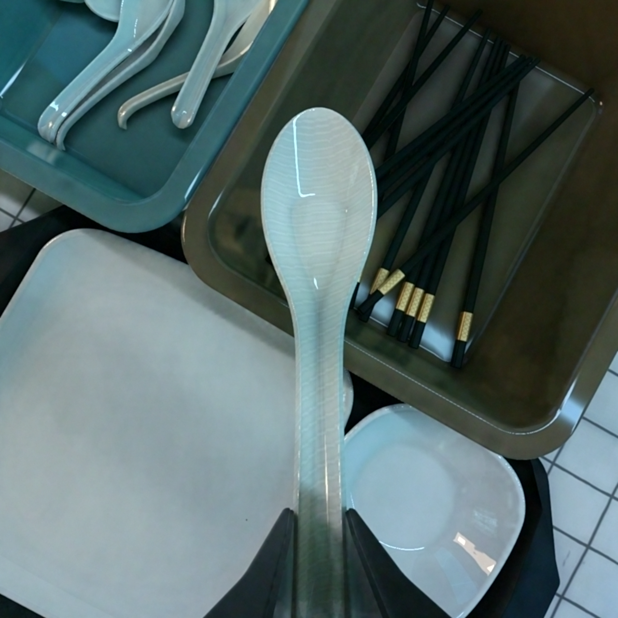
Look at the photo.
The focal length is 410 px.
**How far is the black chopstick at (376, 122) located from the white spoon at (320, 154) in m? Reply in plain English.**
The vector from the black chopstick at (376, 122) to the white spoon at (320, 154) has a length of 0.175 meters.

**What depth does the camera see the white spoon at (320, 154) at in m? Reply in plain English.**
The distance from the camera to the white spoon at (320, 154) is 0.147 meters.

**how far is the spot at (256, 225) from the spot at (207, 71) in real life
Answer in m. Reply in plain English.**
Straight-line distance, the spot at (207, 71) to the spot at (256, 225): 0.123 meters.

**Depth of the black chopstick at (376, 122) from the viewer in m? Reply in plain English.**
The camera sees the black chopstick at (376, 122) at a depth of 0.296 meters.

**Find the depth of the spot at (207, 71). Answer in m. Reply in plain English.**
Measured from the camera, the spot at (207, 71) is 0.286 meters away.

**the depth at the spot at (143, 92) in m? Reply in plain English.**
The range from the camera to the spot at (143, 92) is 0.295 meters.

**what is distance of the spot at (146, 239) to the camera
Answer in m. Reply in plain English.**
The depth at the spot at (146, 239) is 0.291 meters.

